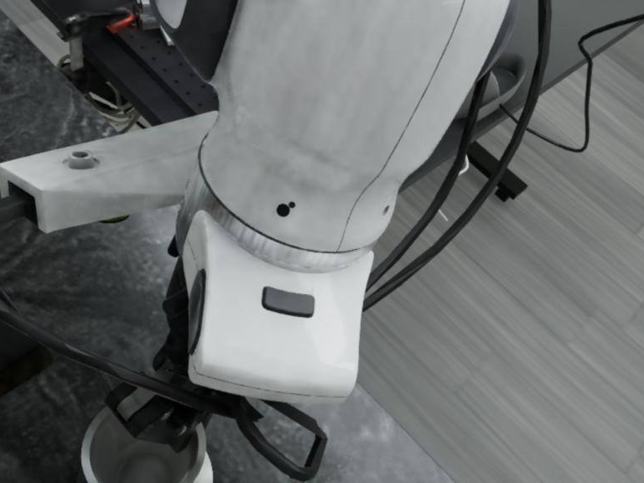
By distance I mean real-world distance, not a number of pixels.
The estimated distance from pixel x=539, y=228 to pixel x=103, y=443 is 172.3 cm.
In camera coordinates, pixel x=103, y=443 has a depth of 41.2 cm.
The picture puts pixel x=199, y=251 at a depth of 26.3 cm.
